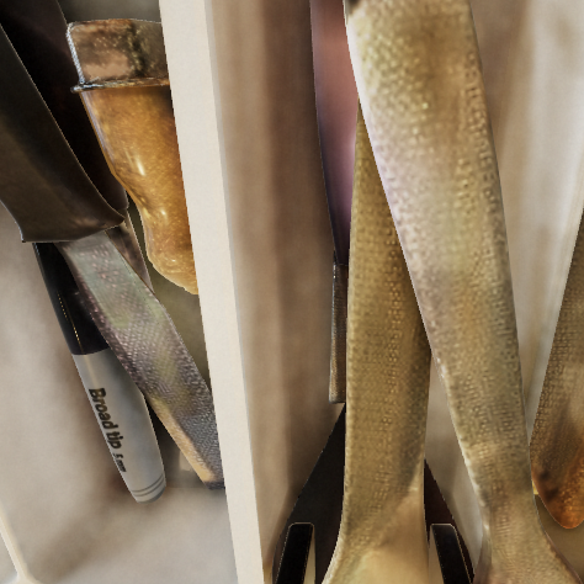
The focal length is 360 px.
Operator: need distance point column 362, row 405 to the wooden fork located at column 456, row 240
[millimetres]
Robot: I get 60 millimetres.
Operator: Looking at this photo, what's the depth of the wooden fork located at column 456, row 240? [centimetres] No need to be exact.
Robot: Roughly 8 centimetres from the viewpoint.
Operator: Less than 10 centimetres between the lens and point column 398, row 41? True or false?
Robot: true
